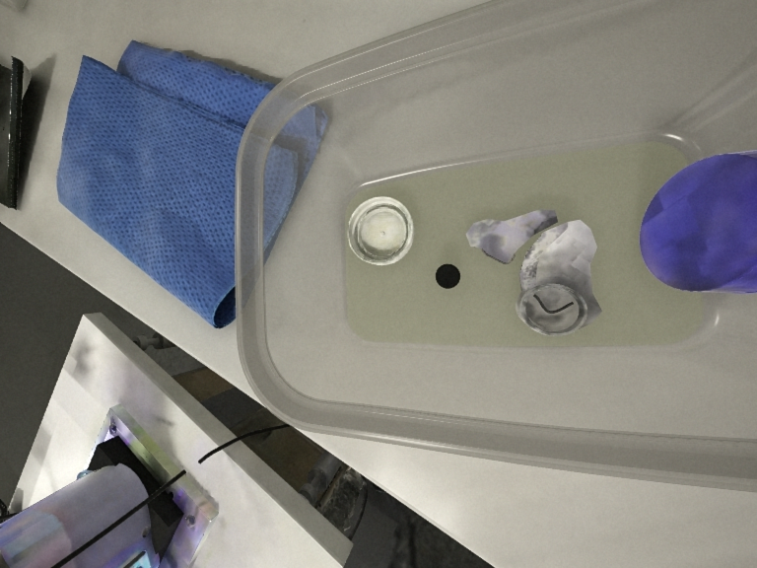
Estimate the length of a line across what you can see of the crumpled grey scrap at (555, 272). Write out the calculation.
Actual span ≈ 4.0 cm
Endpoints: (552, 227), (560, 336)
Span in pixels = √((560 - 552)² + (336 - 227)²) = 109 px
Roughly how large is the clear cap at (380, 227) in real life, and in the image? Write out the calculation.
Actual span ≈ 3.2 cm
Endpoints: (380, 196), (380, 265)
Span in pixels = 265 - 196 = 69 px
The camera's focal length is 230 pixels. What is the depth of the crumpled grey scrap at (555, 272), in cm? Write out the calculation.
Depth = focal length · actual span / span in pixels = 230 · 4.0 / 109 = 8.4 cm
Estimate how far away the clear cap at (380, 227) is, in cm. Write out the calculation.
Depth = focal length · actual span / span in pixels = 230 · 3.2 / 69 = 10.7 cm
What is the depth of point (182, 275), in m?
0.133
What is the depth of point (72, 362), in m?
0.428
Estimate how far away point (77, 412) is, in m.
0.416
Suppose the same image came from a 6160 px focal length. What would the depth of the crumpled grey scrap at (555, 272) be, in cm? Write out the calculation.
Depth = focal length · actual span / span in pixels = 6160 · 4.0 / 109 = 226.1 cm
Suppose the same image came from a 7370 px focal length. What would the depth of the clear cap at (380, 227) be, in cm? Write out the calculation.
Depth = focal length · actual span / span in pixels = 7370 · 3.2 / 69 = 341.8 cm
